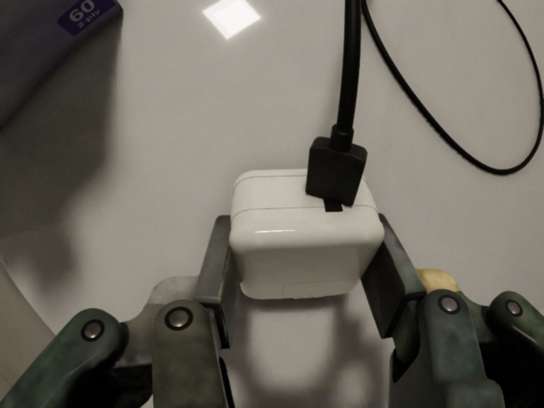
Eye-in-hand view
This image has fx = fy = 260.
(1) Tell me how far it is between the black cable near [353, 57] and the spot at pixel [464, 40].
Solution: 16 centimeters
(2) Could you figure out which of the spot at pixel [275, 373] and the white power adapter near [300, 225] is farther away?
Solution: The spot at pixel [275, 373]
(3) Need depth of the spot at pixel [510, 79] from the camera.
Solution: 13 centimeters
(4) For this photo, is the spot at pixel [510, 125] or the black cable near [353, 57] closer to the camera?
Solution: The black cable near [353, 57]
